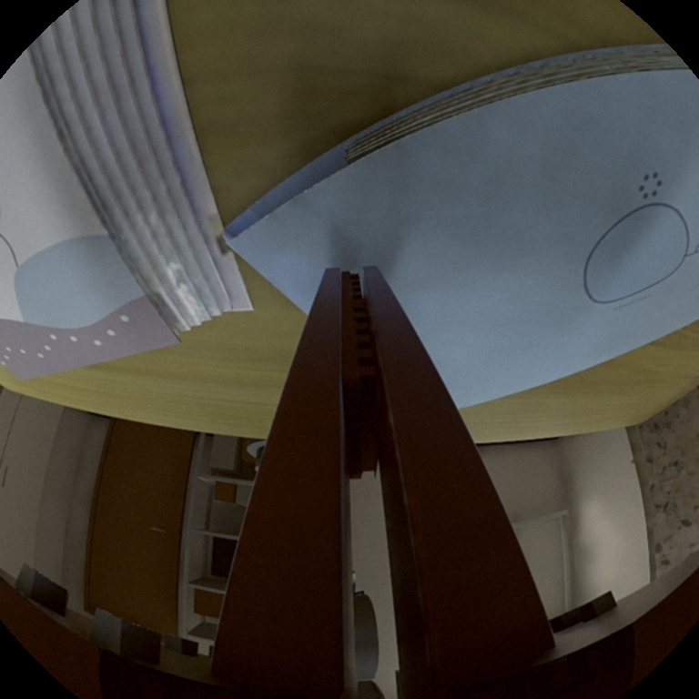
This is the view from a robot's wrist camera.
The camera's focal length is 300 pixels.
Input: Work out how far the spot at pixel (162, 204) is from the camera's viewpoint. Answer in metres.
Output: That's 0.07 m.
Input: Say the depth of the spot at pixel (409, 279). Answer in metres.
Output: Roughly 0.09 m from the viewpoint.
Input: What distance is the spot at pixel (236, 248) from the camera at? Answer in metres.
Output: 0.08 m from the camera.
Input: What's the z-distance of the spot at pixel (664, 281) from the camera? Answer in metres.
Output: It's roughly 0.07 m from the lens.
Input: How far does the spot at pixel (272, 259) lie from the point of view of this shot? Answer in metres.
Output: It's 0.08 m away.
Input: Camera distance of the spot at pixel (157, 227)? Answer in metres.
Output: About 0.08 m from the camera.
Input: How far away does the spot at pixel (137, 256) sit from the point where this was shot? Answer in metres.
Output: Its depth is about 0.08 m.
